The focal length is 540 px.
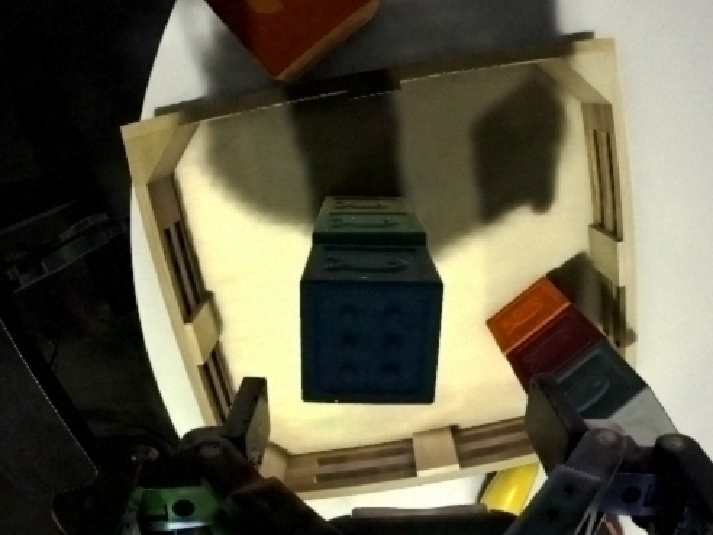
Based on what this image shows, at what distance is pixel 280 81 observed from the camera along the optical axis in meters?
0.33

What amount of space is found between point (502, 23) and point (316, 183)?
0.534ft

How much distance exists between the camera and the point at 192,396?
0.40 metres

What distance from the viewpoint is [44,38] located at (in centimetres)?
98.2

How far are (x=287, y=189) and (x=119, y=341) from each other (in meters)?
1.02

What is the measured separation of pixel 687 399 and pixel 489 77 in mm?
329

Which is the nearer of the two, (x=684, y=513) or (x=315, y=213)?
(x=684, y=513)

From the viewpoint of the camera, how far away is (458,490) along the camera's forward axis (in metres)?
0.43

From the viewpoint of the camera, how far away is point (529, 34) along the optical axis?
1.046 ft

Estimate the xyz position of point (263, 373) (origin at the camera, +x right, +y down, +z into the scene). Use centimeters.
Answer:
(-6.9, 7.9, 38.9)

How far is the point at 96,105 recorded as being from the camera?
1.03 m

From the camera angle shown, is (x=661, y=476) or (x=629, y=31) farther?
(x=629, y=31)

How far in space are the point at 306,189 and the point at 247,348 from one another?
125 mm

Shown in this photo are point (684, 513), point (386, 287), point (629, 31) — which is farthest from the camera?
point (629, 31)

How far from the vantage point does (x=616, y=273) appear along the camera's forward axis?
31.7cm

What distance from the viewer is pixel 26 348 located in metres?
0.38

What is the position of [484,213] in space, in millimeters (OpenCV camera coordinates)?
(86, -35, 352)
